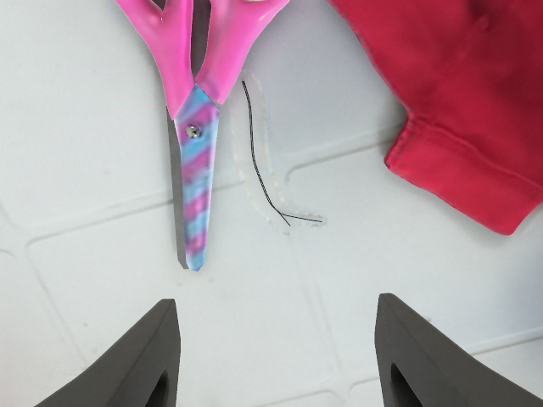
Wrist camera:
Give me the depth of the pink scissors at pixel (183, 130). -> Somewhere near 16.0 centimetres.
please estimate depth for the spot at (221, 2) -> Approximately 14.2 centimetres.
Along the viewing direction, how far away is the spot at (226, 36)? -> Its depth is about 14.6 centimetres.
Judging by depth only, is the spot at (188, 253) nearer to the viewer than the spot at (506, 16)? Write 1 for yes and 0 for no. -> 0
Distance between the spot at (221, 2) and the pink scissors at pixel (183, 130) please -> Roughly 4.0 centimetres in a straight line.
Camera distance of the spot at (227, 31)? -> Around 14.5 centimetres.
